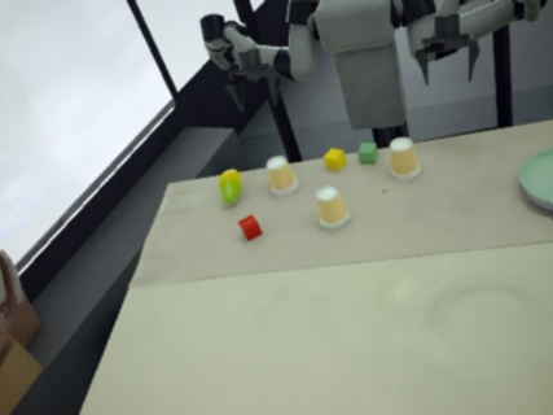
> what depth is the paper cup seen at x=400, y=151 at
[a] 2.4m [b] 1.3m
[b]
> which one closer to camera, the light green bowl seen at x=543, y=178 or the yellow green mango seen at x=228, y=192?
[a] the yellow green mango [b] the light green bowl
[b]
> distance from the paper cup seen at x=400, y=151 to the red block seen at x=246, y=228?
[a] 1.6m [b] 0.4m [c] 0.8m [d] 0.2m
[b]
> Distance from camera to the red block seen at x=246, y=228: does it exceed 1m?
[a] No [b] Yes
[b]
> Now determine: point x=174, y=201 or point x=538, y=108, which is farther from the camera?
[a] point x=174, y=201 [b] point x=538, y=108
[b]
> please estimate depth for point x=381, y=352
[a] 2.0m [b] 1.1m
[b]
